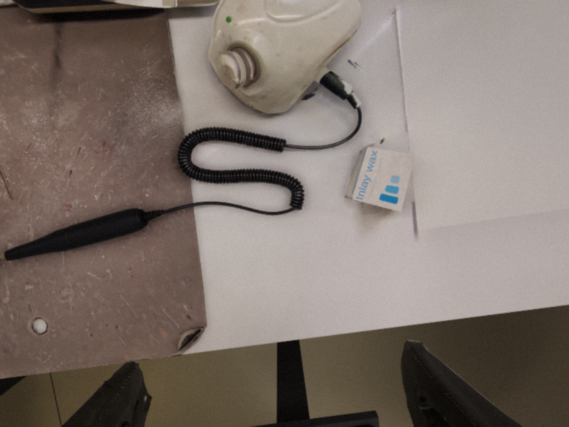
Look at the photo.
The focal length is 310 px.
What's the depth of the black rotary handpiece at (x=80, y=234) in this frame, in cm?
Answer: 33.2 cm
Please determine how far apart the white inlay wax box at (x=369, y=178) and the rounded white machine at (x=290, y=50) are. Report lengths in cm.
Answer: 14.2 cm
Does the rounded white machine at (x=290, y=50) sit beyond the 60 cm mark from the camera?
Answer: no
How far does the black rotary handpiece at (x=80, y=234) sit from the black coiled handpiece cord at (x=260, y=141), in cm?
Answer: 21.6 cm
